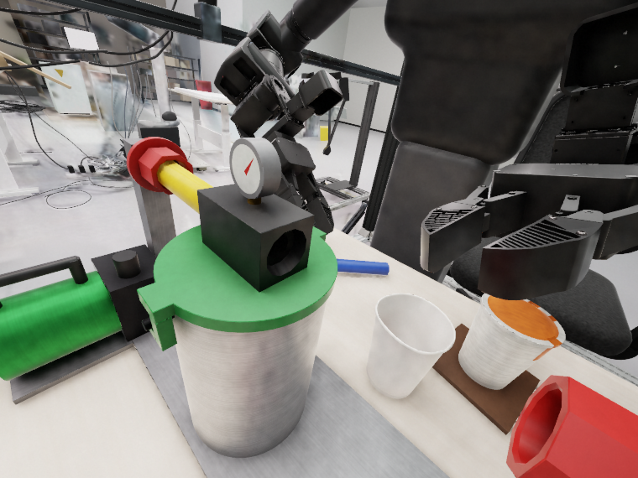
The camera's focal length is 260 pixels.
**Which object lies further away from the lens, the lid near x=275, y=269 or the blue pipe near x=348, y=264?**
The blue pipe

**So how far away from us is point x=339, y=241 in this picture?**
Approx. 54 cm

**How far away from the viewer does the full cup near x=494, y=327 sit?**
Approx. 26 cm

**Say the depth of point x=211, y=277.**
Approx. 15 cm

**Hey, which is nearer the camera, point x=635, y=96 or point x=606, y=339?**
Point x=635, y=96

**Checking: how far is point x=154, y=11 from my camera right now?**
Approx. 62 cm

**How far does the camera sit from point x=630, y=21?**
Approx. 18 cm

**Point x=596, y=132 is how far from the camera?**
Approx. 20 cm

